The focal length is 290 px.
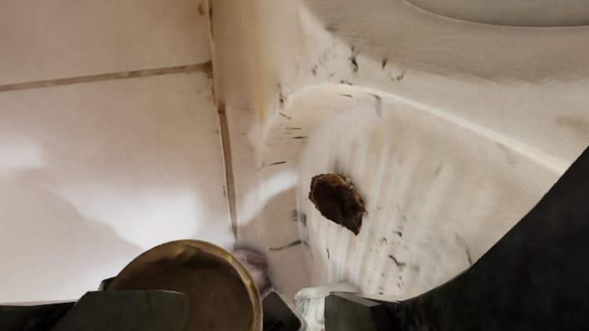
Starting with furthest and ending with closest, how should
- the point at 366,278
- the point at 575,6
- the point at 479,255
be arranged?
the point at 366,278 > the point at 479,255 > the point at 575,6

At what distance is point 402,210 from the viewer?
0.872ft

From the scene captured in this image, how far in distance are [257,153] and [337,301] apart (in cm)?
36.1

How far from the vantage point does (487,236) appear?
19.6 centimetres

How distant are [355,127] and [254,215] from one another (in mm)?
258

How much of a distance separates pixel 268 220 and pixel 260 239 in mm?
39

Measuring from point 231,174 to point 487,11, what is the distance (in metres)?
0.355

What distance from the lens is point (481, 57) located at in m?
0.163

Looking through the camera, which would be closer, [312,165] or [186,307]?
[186,307]

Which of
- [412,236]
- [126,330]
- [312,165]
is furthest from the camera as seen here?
[312,165]

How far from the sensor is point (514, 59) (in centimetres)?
15.0

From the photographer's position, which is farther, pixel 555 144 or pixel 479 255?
pixel 479 255

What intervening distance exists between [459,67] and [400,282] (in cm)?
20.8

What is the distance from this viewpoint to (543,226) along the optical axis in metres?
0.018

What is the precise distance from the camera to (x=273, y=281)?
0.527m

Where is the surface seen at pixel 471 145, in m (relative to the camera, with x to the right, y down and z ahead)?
(0.118, -0.013, 0.201)

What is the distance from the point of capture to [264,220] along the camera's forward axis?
0.505 meters

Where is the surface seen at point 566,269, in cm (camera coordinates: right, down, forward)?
(1.5, 0.6, 1.7)

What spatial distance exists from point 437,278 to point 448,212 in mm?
59

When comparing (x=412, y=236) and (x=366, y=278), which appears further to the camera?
(x=366, y=278)

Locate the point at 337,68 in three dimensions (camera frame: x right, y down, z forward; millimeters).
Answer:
(33, -75, 227)

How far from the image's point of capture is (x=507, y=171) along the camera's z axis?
183 mm

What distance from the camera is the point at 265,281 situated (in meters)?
0.522
